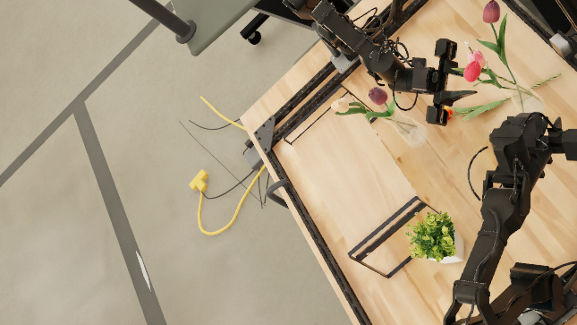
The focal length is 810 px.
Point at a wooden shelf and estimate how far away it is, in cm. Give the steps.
Position in the image: (355, 152)
Endpoints: (326, 205), (395, 161)
Size in pixels = sqrt((395 - 326)**2 + (205 - 161)**2) = 82 px
True size ~ 19.6 cm
Distance from the camera = focal length * true size / size in pixels = 810 * 19.6 / 82 = 193.6 cm
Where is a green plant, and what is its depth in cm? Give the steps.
Position in the image: (444, 236)
Endpoints: (430, 212), (437, 262)
Size in pixels = sqrt((437 - 430)**2 + (262 - 212)**2) = 50 px
True size ~ 10.6 cm
Distance from the camera = focal length * true size / size in pixels = 810 * 10.6 / 50 = 171.7 cm
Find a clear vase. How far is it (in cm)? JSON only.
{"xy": [520, 95], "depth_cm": 175.3}
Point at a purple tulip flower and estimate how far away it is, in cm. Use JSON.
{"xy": [376, 95], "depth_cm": 171.1}
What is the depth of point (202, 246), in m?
3.443
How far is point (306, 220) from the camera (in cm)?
207.4
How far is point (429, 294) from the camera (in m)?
1.804
